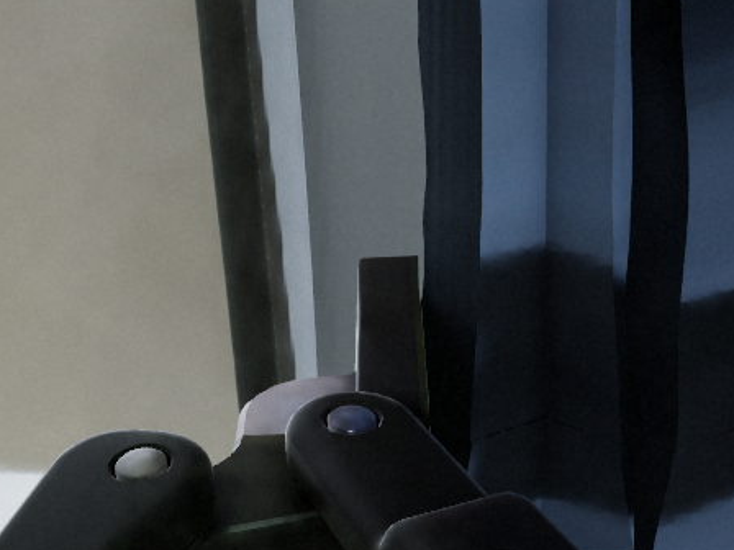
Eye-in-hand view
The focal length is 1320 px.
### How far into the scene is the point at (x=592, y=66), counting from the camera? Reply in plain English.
I'd estimate 13 cm.

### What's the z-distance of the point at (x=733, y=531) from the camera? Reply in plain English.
Its depth is about 16 cm.

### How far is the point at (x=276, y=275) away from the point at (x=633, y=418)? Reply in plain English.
About 16 cm, straight-line.

